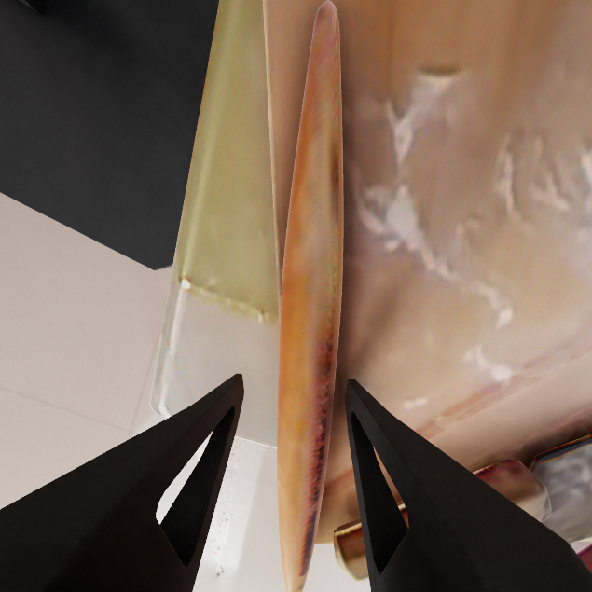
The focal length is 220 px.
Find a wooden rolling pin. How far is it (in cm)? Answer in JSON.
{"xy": [296, 482], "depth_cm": 10.3}
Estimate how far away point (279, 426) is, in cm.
10.1
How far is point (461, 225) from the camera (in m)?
0.090
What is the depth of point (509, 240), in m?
0.092
